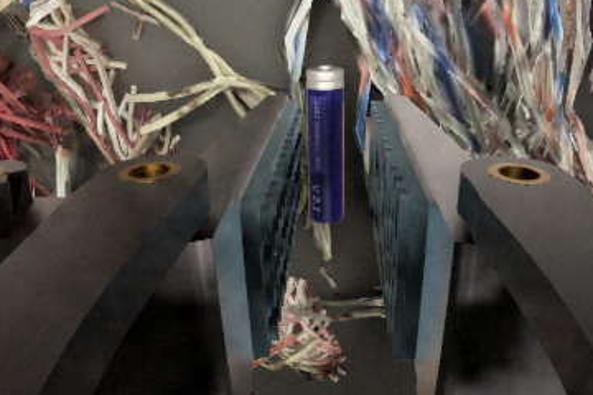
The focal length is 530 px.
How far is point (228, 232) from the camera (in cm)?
5.1
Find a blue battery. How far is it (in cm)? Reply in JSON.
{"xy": [323, 145], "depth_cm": 14.1}
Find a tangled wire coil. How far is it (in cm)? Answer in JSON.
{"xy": [493, 20], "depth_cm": 10.3}
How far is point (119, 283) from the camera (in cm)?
3.0
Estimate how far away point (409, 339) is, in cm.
6.4
